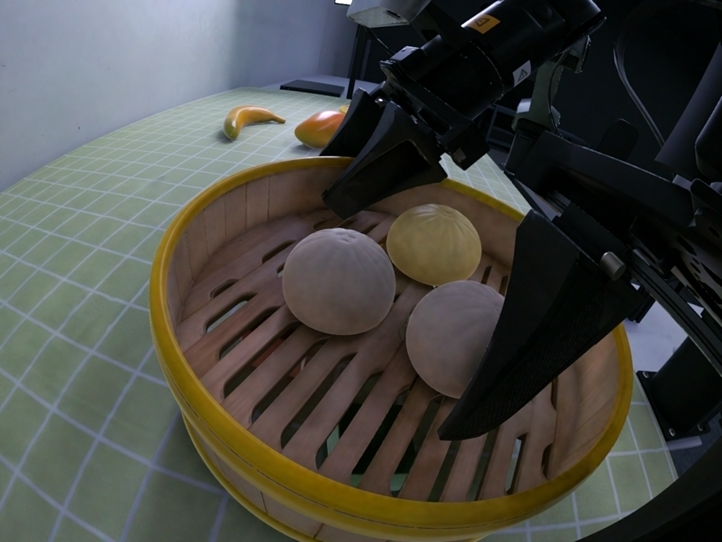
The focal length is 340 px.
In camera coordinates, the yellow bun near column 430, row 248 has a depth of 17 centimetres.
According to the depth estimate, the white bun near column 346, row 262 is 13 centimetres from the camera.
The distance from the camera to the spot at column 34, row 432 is 11 centimetres.
